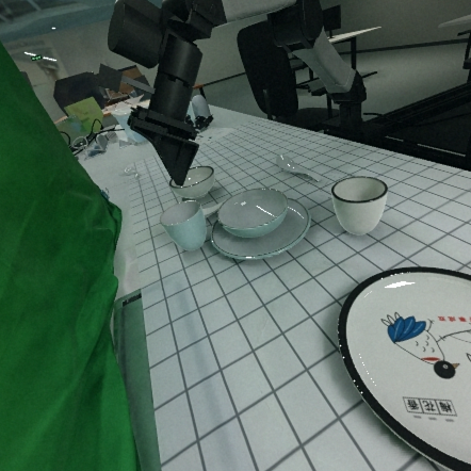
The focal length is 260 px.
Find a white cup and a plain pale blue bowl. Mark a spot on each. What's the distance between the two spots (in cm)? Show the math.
White cup: pixel (352, 204), depth ≈ 35.8 cm
Plain pale blue bowl: pixel (242, 216), depth ≈ 49.3 cm
Gap across the image ≈ 15.5 cm
Depth gap = 49.3 − 35.8 = 13.5 cm
Distance = √(gap across the image² + depth gap²) = √(15.5² + 13.5²) = 20.6 cm
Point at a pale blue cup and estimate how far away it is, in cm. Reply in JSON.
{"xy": [187, 233], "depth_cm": 43.0}
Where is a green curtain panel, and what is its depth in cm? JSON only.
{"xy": [78, 240], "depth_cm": 41.9}
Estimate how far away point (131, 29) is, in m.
0.315
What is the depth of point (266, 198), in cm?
49.8
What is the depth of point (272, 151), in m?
0.790
